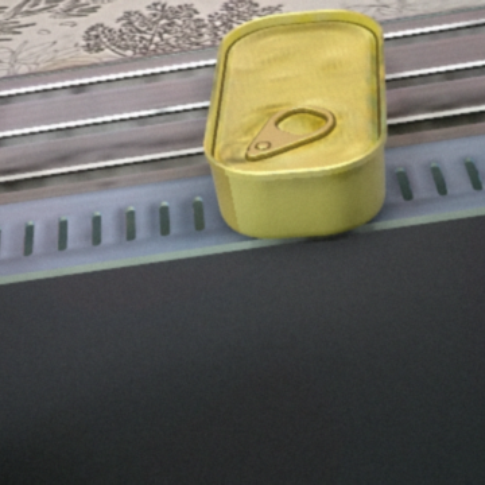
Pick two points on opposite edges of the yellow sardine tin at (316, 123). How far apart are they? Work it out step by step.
Physical size ~ 5.6 cm
Edges: (206, 123), (386, 123)
Apparent size = 386 - 206 = 180 px
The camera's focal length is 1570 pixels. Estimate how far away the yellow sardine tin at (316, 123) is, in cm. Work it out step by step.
Depth = focal length * physical size / apparent size = 1570 * 5.6 / 180 = 48.8 cm
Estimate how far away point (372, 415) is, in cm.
41.0
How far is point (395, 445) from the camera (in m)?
0.399
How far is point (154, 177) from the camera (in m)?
0.521
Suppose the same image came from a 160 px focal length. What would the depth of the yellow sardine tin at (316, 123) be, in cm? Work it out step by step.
Depth = focal length * physical size / apparent size = 160 * 5.6 / 180 = 5.0 cm
